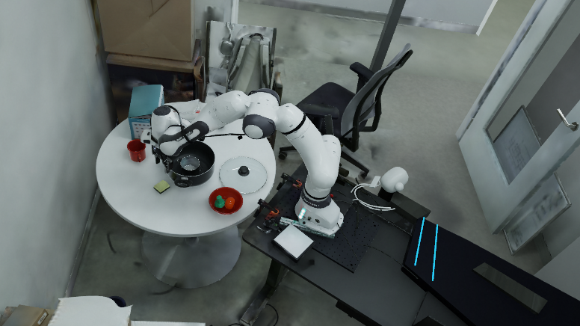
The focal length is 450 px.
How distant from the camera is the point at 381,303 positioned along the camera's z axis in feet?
6.086

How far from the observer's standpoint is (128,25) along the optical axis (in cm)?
263.1

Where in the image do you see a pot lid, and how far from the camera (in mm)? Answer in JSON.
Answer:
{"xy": [255, 174], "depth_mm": 2302}

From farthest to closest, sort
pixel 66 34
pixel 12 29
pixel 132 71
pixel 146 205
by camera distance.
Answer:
pixel 132 71 → pixel 66 34 → pixel 146 205 → pixel 12 29

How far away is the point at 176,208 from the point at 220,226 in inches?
9.03

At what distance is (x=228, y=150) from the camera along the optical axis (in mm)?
2424

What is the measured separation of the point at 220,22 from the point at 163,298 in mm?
1716

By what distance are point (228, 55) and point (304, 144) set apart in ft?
4.945

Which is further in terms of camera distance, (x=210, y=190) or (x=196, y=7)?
(x=196, y=7)

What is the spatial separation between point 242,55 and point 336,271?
149.2 cm

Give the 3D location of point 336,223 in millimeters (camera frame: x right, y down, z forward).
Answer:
(208, 272, 2013)

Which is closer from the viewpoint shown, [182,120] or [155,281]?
[182,120]

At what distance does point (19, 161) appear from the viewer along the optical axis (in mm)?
1843

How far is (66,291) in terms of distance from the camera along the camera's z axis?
2.438m

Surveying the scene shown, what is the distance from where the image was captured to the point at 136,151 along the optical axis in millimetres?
2323

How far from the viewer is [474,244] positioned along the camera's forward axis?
2.062 meters

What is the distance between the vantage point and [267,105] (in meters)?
1.655

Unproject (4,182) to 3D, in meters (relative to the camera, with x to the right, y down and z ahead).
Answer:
(-1.106, 0.077, 1.733)
